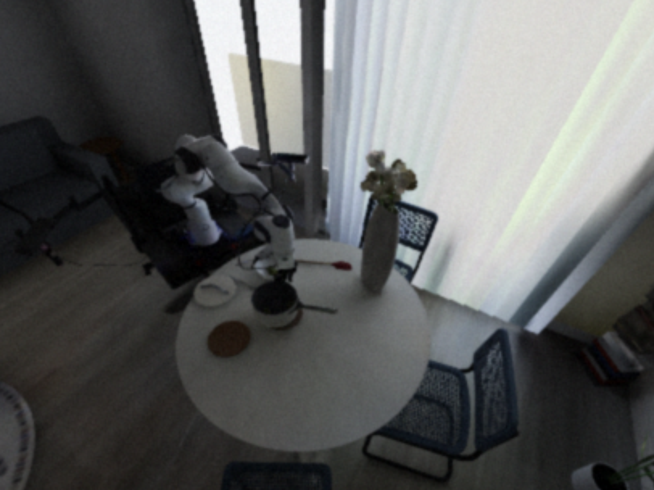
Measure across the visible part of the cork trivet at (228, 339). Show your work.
Physical span ≈ 17.8 cm
Edge pixels: (208, 339), (249, 339)
Span in pixels = 249 - 208 = 41 px
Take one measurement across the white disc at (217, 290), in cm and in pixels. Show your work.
Physical span ≈ 19.3 cm
Edge pixels: (195, 290), (234, 290)
Span in pixels = 234 - 195 = 39 px
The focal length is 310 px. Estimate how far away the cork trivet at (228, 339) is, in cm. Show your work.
Distance = focal length * physical span / span in pixels = 310 * 17.8 / 41 = 134.6 cm
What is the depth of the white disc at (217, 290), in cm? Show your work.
Distance = focal length * physical span / span in pixels = 310 * 19.3 / 39 = 153.4 cm
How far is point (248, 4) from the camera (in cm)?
194.5
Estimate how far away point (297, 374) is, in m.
1.225
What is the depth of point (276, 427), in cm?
108.8
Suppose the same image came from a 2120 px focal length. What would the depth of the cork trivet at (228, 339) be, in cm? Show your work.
Distance = focal length * physical span / span in pixels = 2120 * 17.8 / 41 = 920.4 cm
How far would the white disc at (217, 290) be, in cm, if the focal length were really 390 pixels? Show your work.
Distance = focal length * physical span / span in pixels = 390 * 19.3 / 39 = 193.0 cm
